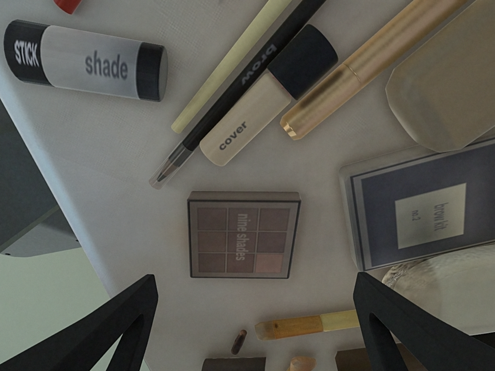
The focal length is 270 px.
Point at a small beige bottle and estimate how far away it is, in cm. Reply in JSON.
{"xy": [267, 101], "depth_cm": 11.7}
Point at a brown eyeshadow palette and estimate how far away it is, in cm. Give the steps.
Location: (246, 222)
Endpoints: (188, 234), (296, 235)
Span in pixels = √((296 - 188)² + (235 - 234)²) = 108 px
Real span ≈ 6.3 cm
Distance = focal length × real span / span in pixels = 270 × 6.3 / 108 = 15.8 cm
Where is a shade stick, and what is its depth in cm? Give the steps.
Location: (116, 55)
Endpoints: (96, 93), (106, 35)
Span in pixels = √((106 - 96)² + (93 - 35)²) = 59 px
Real span ≈ 2.4 cm
Distance = focal length × real span / span in pixels = 270 × 2.4 / 59 = 11.0 cm
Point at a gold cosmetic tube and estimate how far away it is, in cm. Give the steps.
Location: (321, 105)
Endpoints: (310, 91), (330, 114)
Span in pixels = √((330 - 310)² + (114 - 91)²) = 30 px
Real span ≈ 1.4 cm
Distance = focal length × real span / span in pixels = 270 × 1.4 / 30 = 12.6 cm
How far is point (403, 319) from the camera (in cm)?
7.5
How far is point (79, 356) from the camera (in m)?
0.065
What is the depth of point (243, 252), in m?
0.160
